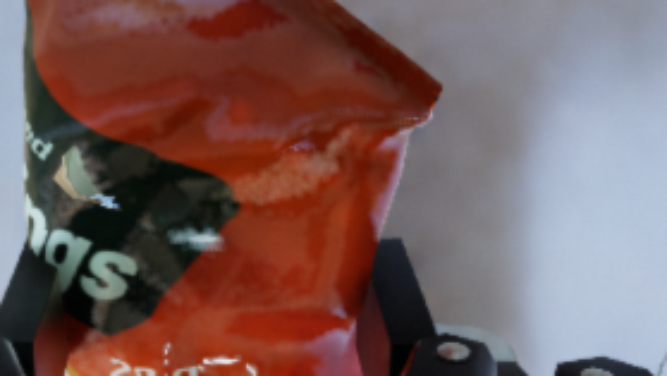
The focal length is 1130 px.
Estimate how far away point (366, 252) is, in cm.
17.4
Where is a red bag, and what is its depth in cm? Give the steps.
Location: (180, 231)
Edge pixels: (24, 126), (390, 203)
Span in the image = √((390 - 24)² + (203 - 126)²) = 374 px
Real span ≈ 5.8 cm
Depth = focal length × real span / span in the image = 1130 × 5.8 / 374 = 17.5 cm
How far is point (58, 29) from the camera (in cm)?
18.3
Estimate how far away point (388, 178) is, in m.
0.159
